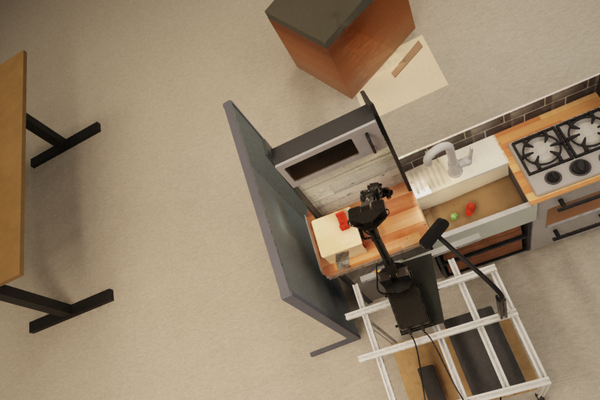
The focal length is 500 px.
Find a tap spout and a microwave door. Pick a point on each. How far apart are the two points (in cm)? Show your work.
Tap spout: pixel (449, 145), depth ≈ 158.3 cm
Microwave door: pixel (307, 161), depth ≈ 151.8 cm
Offset in the image plane ≈ 46.1 cm
Depth offset = 158.3 - 151.8 = 6.5 cm
Total distance = √(offset in the image plane² + depth offset²) = √(46.1² + 6.5²) = 46.6 cm
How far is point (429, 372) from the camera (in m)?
1.863
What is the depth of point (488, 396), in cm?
142.8
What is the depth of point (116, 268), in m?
3.050
